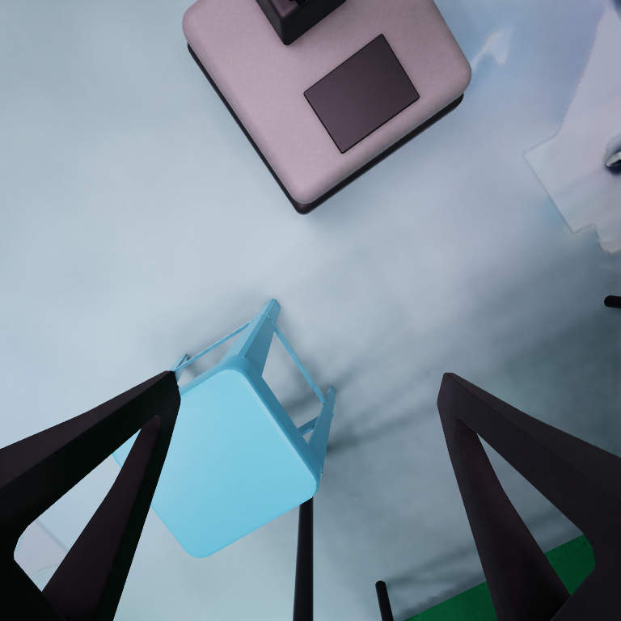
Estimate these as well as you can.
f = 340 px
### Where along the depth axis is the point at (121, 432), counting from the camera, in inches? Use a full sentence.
The camera sees the point at (121, 432) at a depth of 3.2 inches.

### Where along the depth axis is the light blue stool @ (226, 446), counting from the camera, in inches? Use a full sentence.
The camera sees the light blue stool @ (226, 446) at a depth of 21.9 inches.

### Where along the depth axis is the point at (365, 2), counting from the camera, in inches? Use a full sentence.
The camera sees the point at (365, 2) at a depth of 27.0 inches.

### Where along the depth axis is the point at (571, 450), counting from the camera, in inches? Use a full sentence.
The camera sees the point at (571, 450) at a depth of 2.5 inches.

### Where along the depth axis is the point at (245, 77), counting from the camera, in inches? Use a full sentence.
The camera sees the point at (245, 77) at a depth of 27.9 inches.

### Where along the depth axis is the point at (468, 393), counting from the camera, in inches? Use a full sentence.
The camera sees the point at (468, 393) at a depth of 3.7 inches.

